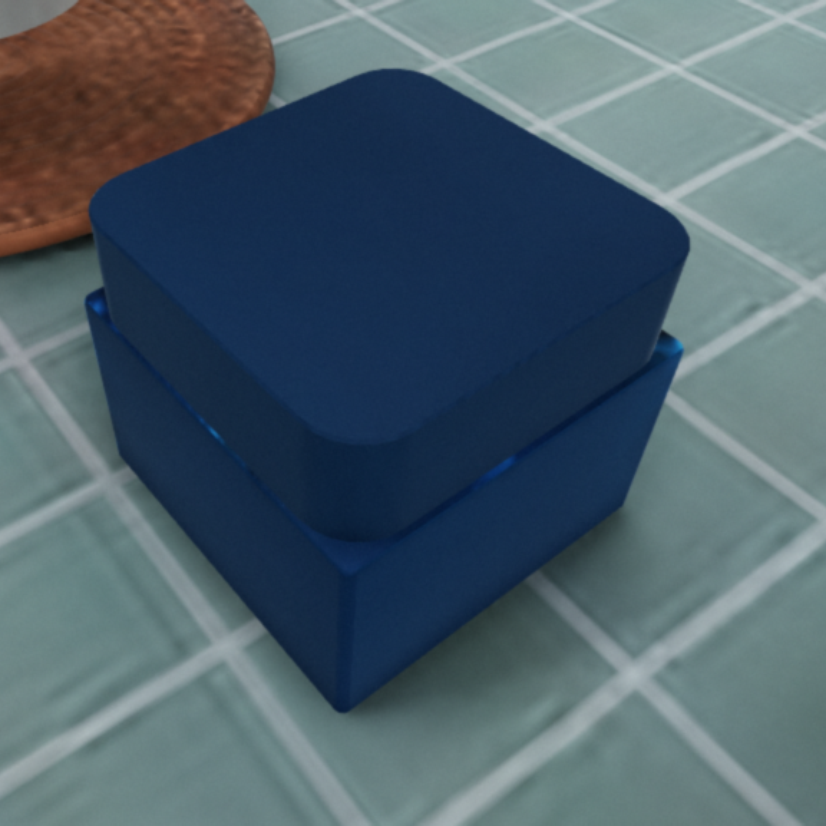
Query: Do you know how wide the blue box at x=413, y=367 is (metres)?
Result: It measures about 0.082 metres.
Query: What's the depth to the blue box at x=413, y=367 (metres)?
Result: Roughly 0.109 metres from the viewpoint.
